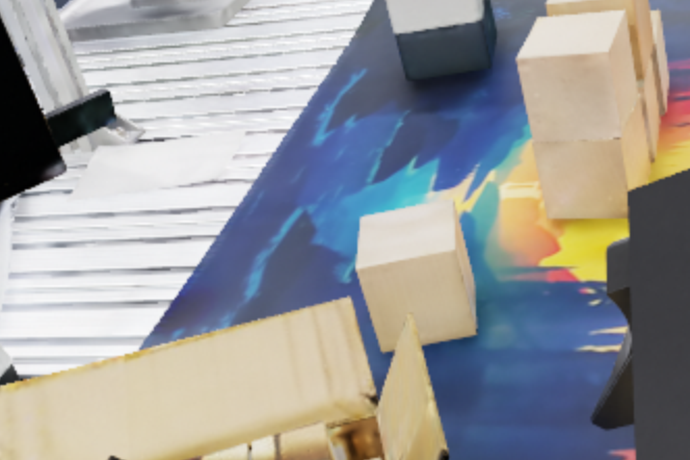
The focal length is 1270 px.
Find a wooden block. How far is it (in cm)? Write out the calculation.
Pixel: (422, 271)
Endpoints: (401, 208), (428, 343)
Span in the image = √((428 - 401)² + (343 - 208)²) = 138 px
Actual span ≈ 8.2 cm
Depth = focal length · actual span / span in the image = 1270 · 8.2 / 138 = 75.5 cm
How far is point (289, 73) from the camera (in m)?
1.126
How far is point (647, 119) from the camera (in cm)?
84.0
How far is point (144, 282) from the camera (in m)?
0.867
